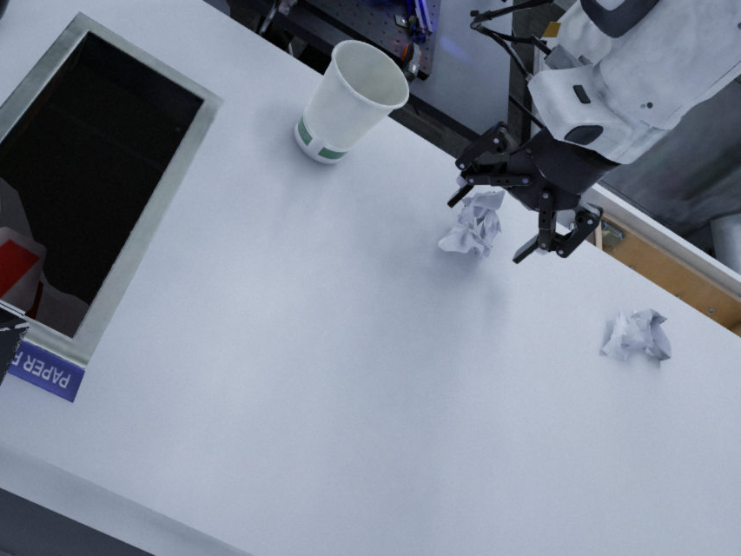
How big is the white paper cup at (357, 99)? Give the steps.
Physical size ≈ 12.7 cm
Opposite edges: (327, 163), (381, 51)
Size in the image = √((381 - 327)² + (163 - 51)²) = 124 px
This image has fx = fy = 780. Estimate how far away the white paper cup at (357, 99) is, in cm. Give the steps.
Depth = focal length · physical size / size in the image = 780 · 12.7 / 124 = 79.9 cm
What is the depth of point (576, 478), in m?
0.772
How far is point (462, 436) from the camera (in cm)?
72.8
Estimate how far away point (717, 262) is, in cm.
126.5
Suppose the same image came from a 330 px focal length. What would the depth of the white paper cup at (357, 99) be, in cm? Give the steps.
Depth = focal length · physical size / size in the image = 330 · 12.7 / 124 = 33.8 cm
